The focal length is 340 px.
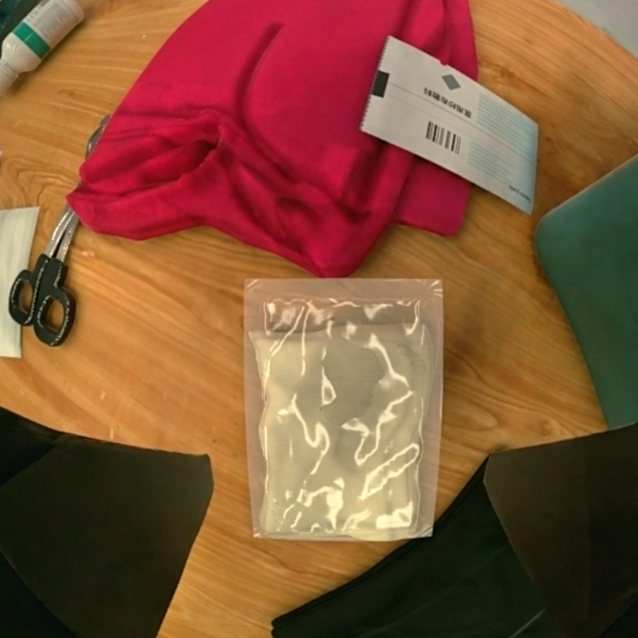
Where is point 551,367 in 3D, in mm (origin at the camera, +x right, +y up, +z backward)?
(117, -25, -145)

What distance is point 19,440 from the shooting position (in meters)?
0.030

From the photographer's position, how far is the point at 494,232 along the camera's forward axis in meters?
0.149

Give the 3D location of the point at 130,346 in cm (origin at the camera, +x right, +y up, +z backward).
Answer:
(-9.5, -1.4, -15.5)

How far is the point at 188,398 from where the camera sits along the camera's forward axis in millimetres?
153

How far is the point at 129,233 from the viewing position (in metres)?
0.149

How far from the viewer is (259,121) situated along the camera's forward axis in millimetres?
133

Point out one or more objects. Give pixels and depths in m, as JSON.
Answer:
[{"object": "white bottle", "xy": [75, 17], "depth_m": 0.155}, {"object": "clear bag", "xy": [366, 436], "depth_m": 0.134}, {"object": "pink folded cloth", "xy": [309, 56], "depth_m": 0.132}, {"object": "scissors", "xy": [46, 267], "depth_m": 0.154}]

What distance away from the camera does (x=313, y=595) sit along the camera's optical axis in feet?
0.482

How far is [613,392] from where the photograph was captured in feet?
0.403

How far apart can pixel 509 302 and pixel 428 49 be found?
137 mm

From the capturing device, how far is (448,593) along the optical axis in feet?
0.409

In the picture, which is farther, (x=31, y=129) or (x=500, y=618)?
(x=31, y=129)

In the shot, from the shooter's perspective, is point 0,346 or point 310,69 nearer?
point 310,69

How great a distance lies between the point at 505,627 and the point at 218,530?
17.5 cm

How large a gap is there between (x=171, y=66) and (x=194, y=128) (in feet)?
0.174

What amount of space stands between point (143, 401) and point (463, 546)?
0.560ft

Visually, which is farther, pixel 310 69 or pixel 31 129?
pixel 31 129
